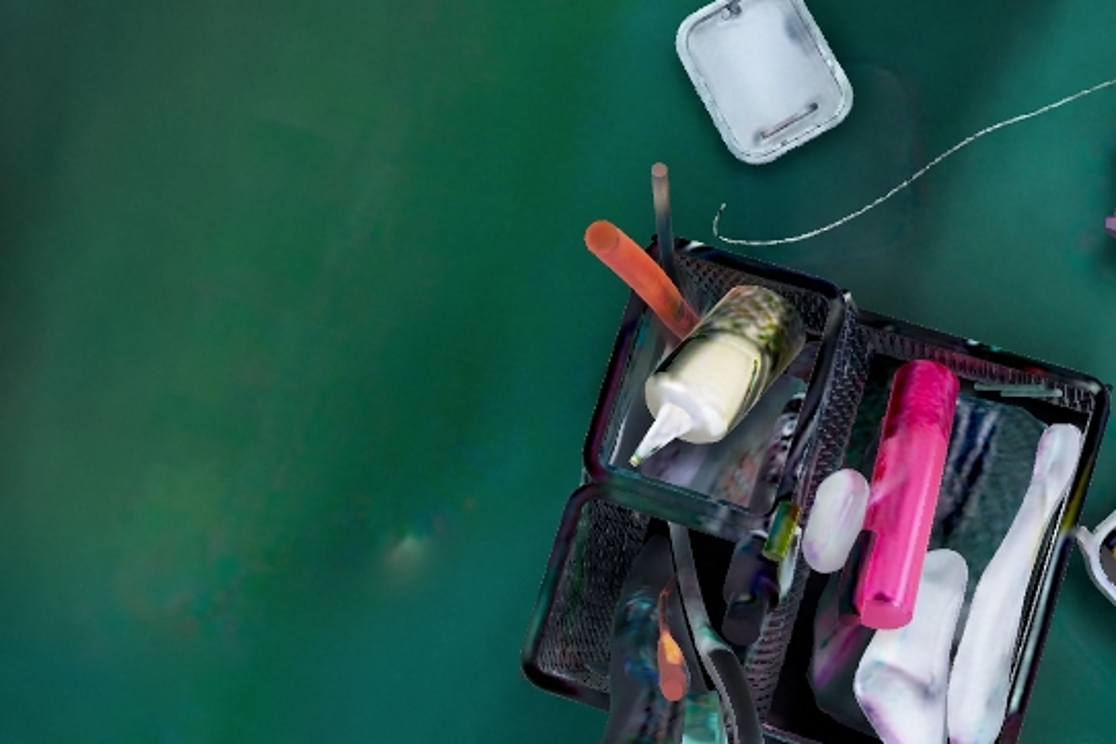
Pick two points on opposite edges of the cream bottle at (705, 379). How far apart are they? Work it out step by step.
Actual span: about 2.1 cm
Opposite edges: (673, 349), (745, 415)
Apparent span = sqrt((745 - 673)^2 + (415 - 349)^2) = 98 px
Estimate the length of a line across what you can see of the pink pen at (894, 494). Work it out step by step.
Actual span: about 1.6 cm
Opposite edges: (869, 489), (936, 503)
Apparent span = sqrt((936 - 869)^2 + (503 - 489)^2) = 68 px
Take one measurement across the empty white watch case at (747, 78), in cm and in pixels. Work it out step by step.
Actual span: about 3.6 cm
Opposite edges: (703, 103), (824, 37)
Apparent span = sqrt((824 - 703)^2 + (103 - 37)^2) = 138 px
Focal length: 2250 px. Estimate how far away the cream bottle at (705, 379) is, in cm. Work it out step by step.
Distance from the camera = focal length * actual span / apparent span = 2250 * 2.1 / 98 = 48.2 cm
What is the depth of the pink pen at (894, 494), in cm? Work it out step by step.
Distance from the camera = focal length * actual span / apparent span = 2250 * 1.6 / 68 = 52.9 cm
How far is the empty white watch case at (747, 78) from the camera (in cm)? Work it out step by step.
Distance from the camera = focal length * actual span / apparent span = 2250 * 3.6 / 138 = 58.7 cm
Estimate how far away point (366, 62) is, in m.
0.607
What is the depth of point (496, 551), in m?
0.582
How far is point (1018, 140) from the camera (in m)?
0.575
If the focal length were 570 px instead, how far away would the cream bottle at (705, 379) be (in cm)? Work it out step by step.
Distance from the camera = focal length * actual span / apparent span = 570 * 2.1 / 98 = 12.2 cm
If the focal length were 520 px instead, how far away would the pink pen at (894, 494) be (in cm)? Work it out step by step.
Distance from the camera = focal length * actual span / apparent span = 520 * 1.6 / 68 = 12.2 cm
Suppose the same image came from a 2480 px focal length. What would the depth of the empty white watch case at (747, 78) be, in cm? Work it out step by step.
Distance from the camera = focal length * actual span / apparent span = 2480 * 3.6 / 138 = 64.7 cm
